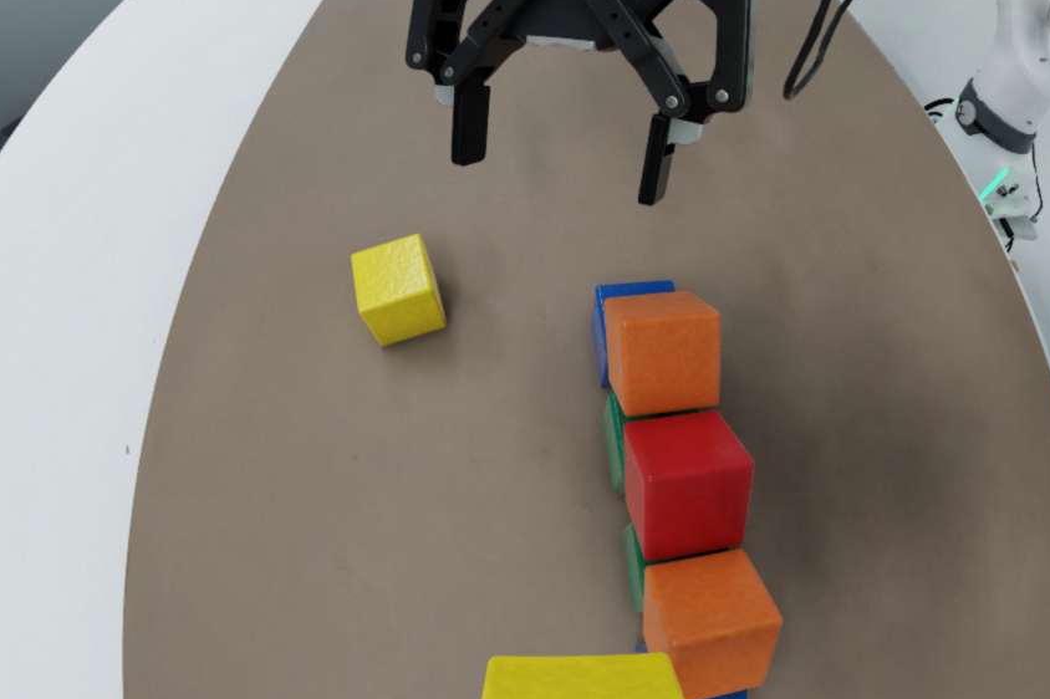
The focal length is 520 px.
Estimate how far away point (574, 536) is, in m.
0.301
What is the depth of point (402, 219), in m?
0.393
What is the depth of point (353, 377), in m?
0.343
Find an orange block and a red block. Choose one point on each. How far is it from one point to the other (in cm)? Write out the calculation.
Orange block: at (647, 347), depth ~ 23.7 cm
Red block: at (702, 513), depth ~ 21.7 cm
Gap across the image ~ 7.6 cm
Depth gap = 23.7 - 21.7 = 2.0 cm
Distance = sqrt(gap across the image**2 + depth gap**2) = sqrt(7.6**2 + 2.0**2) = 7.9 cm
